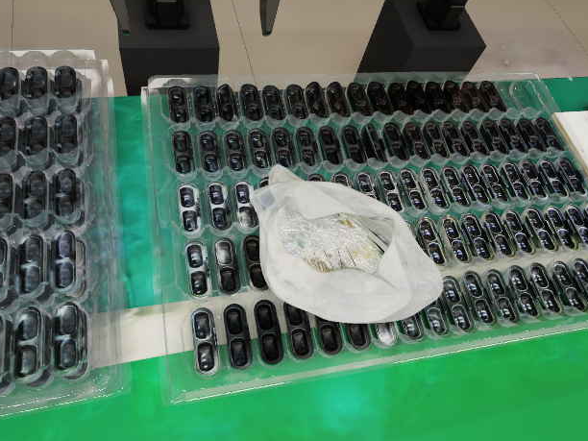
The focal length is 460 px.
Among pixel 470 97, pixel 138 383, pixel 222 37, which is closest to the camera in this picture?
pixel 138 383

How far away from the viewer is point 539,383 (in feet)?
1.678

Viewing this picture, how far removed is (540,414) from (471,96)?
439mm

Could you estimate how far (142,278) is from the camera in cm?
48.7

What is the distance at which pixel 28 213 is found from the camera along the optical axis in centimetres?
46.6

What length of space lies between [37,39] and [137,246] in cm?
148.1

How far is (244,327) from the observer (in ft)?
1.523

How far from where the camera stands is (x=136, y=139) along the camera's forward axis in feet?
1.874

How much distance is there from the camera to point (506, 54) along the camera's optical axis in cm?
206.5

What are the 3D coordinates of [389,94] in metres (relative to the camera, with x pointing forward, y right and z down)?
(0.677, 0.140, -0.184)

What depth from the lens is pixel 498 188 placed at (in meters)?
0.624

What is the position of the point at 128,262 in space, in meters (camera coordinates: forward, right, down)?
(0.493, -0.177, 0.045)

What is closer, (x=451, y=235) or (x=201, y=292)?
(x=201, y=292)

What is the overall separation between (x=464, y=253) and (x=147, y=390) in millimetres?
386

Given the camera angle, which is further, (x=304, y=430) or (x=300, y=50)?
(x=300, y=50)

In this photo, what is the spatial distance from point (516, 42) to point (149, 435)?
228.8cm

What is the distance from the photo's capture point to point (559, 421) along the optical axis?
19.48 inches
